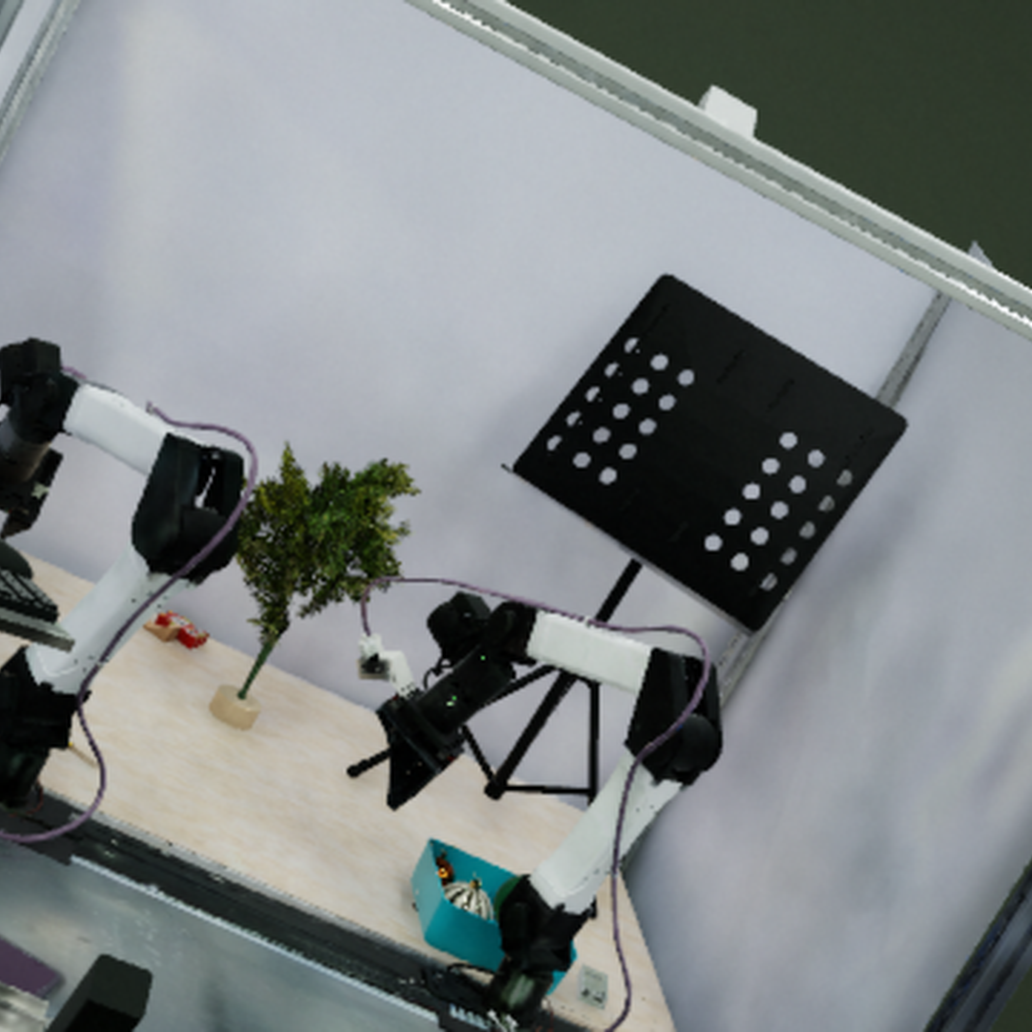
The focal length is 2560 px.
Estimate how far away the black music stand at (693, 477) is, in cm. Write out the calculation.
Actual span ≈ 39.2 cm
Opposite edges: (573, 389), (808, 561)
Span in pixels = sqrt((808 - 573)^2 + (561 - 389)^2) = 291 px
Distance from the camera = focal length * actual span / span in pixels = 2560 * 39.2 / 291 = 344.9 cm
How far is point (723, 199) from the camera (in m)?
3.411
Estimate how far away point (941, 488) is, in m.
3.223
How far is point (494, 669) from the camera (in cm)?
291.6
